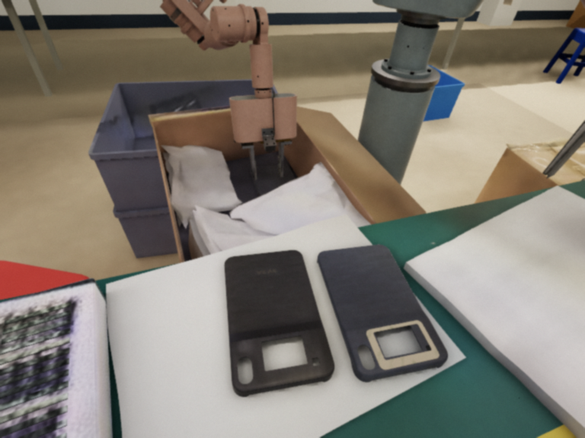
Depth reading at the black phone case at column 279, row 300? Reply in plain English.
Maybe 45.8 cm.
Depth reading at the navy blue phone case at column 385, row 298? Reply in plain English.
Maybe 47.1 cm.
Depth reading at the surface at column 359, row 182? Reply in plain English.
Maybe 76.9 cm.
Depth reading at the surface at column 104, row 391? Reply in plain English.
Maybe 35.3 cm.
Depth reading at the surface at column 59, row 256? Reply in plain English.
Maybe 140.5 cm.
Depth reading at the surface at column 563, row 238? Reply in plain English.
Maybe 58.0 cm.
